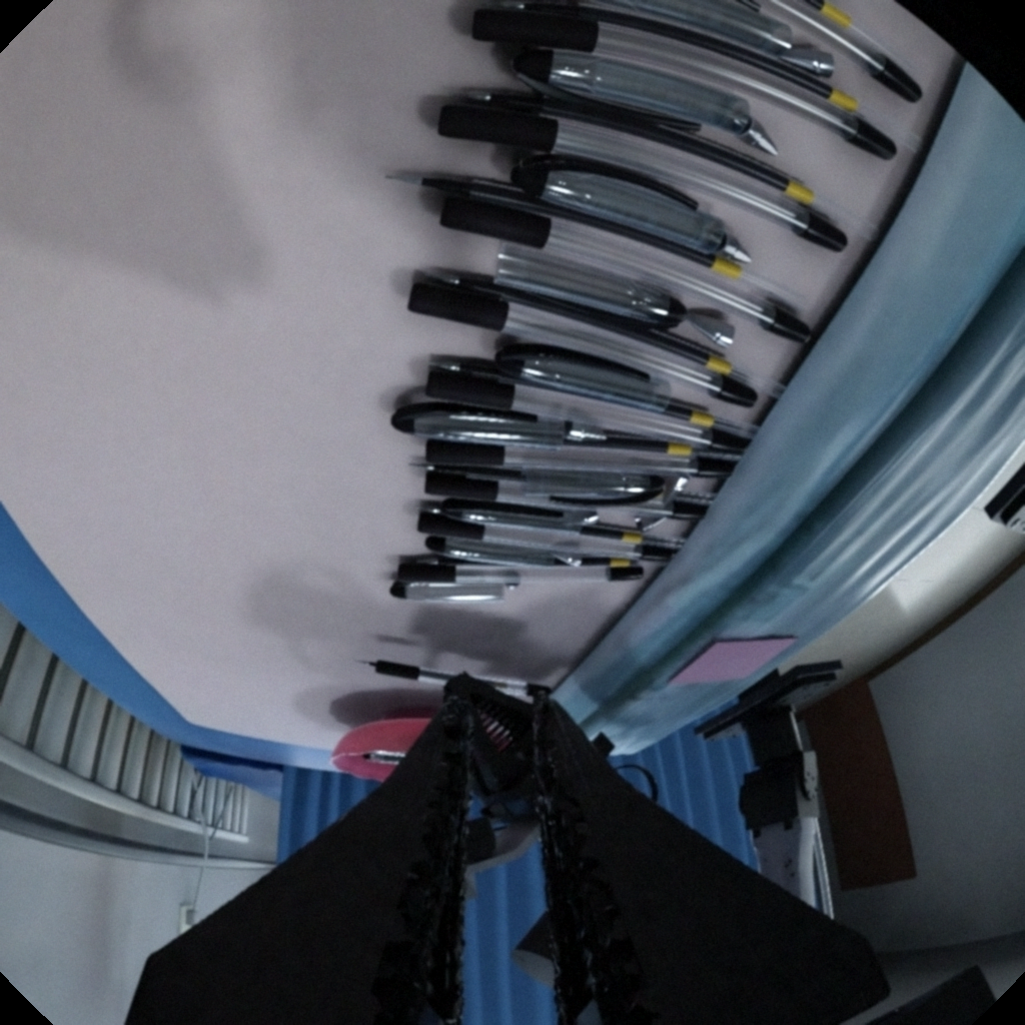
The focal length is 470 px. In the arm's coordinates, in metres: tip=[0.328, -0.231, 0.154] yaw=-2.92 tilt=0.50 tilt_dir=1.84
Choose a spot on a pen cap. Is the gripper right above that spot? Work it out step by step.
Pen cap: pixel (580, 175)
Spot straight below the gripper: (488, 400)
Gap right in the image ≈ 0.024 m
Gap up in the image ≈ 0.079 m
Image right, in the arm's axes = (cos(yaw), sin(yaw)) = (cos(-2.92), sin(-2.92)) = (-0.976, -0.220)
Image up, in the arm's axes = (-sin(yaw), cos(yaw)) = (0.220, -0.976)
Move = gap right · image right + gap up · image up = 0.024 · (-0.976, -0.220) + 0.079 · (0.220, -0.976) = (-0.006, -0.082) m
Goal = tip + move = (0.328, -0.231) + (-0.006, -0.082) = (0.322, -0.313) m
Length of the move = √((-0.006)² + (-0.082)²) = 0.082 m
Lined up (within 0.02 m)? 0.082 ≥ 0.02, so no
